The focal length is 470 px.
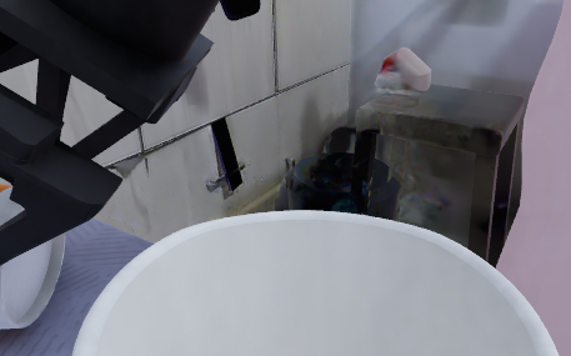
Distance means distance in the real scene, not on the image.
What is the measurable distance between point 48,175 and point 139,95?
0.104ft

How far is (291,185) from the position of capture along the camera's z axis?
1019mm

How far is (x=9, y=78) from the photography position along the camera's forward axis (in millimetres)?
550

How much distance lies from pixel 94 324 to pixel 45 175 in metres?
0.066

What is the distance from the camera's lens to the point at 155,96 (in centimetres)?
13.4

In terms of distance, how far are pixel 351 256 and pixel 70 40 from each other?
9.4 cm

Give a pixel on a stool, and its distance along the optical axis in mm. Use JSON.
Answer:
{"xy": [454, 109], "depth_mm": 777}

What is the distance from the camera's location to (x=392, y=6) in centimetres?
114.5

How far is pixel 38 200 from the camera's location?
0.425ft

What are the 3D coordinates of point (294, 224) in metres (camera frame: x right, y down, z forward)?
(0.002, 0.010, 0.107)

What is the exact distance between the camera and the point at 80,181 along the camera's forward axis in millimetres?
134

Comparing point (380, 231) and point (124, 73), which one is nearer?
point (380, 231)

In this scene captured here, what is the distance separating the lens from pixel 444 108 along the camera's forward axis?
0.784m

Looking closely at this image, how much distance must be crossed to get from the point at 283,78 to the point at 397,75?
309mm

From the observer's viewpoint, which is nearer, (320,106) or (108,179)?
(108,179)

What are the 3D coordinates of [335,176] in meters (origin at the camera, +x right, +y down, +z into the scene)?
(0.126, -0.004, 1.162)

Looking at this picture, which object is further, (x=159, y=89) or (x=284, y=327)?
(x=159, y=89)

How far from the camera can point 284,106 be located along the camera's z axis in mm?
1033
